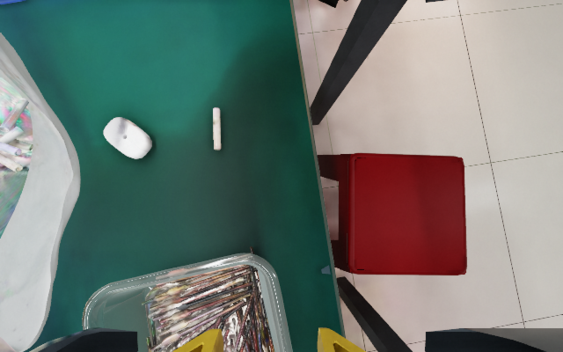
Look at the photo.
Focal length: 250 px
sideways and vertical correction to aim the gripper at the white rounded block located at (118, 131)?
12 centimeters to the left, 5 centimeters up.
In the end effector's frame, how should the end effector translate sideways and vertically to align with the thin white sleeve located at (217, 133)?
5 centimeters to the left, 4 centimeters up.
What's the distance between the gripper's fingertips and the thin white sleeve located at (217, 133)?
14 centimeters.
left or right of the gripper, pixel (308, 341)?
Right.
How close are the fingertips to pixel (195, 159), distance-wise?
14 centimeters.
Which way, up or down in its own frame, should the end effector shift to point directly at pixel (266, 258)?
Down.
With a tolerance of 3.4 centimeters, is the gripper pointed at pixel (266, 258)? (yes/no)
No.
